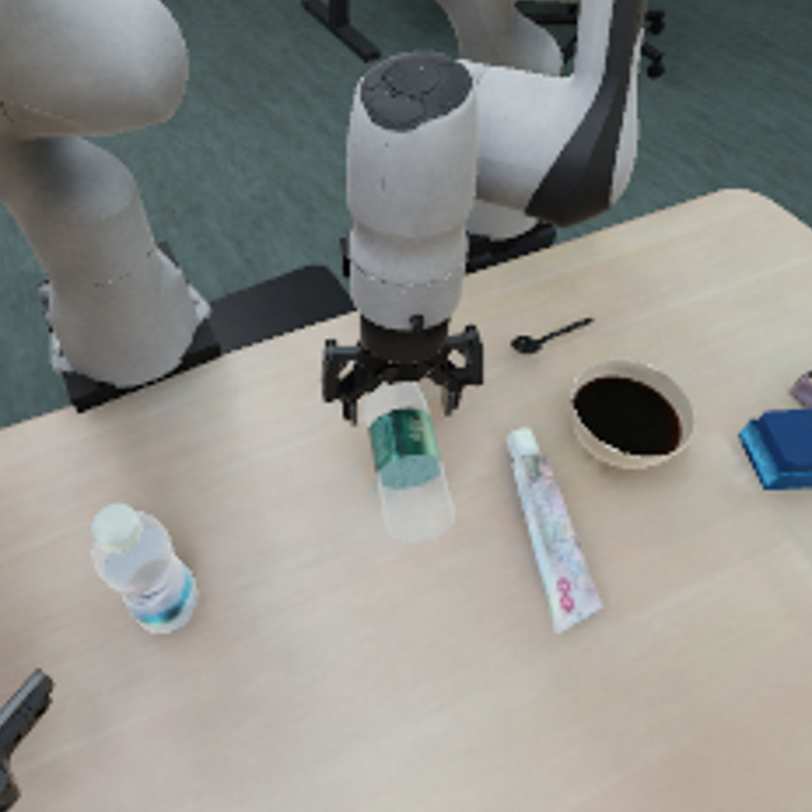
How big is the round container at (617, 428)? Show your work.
Real span ≈ 11.8 cm
Edges: (570, 414), (695, 414)
Apparent span = 695 - 570 = 125 px
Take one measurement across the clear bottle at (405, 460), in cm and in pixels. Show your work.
Real span ≈ 6.3 cm
Edges: (374, 468), (440, 452)
Apparent span = √((440 - 374)² + (468 - 452)²) = 68 px
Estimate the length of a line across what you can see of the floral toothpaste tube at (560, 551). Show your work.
Real span ≈ 15.0 cm
Edges: (535, 451), (578, 618)
Apparent span = √((578 - 535)² + (618 - 451)²) = 172 px
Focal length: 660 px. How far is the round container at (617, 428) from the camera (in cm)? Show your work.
Depth = focal length · real span / apparent span = 660 · 11.8 / 125 = 62.3 cm
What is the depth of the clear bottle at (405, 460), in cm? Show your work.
Depth = focal length · real span / apparent span = 660 · 6.3 / 68 = 61.1 cm
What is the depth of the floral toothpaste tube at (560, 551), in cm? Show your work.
Depth = focal length · real span / apparent span = 660 · 15.0 / 172 = 57.6 cm
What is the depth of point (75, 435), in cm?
71.1
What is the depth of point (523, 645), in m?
0.560
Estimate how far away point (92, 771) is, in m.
0.511
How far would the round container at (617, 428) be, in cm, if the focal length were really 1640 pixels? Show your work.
Depth = focal length · real span / apparent span = 1640 · 11.8 / 125 = 154.8 cm
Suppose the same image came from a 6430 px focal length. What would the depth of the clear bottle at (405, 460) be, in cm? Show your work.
Depth = focal length · real span / apparent span = 6430 · 6.3 / 68 = 595.7 cm
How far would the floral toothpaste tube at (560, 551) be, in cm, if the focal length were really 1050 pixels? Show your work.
Depth = focal length · real span / apparent span = 1050 · 15.0 / 172 = 91.6 cm
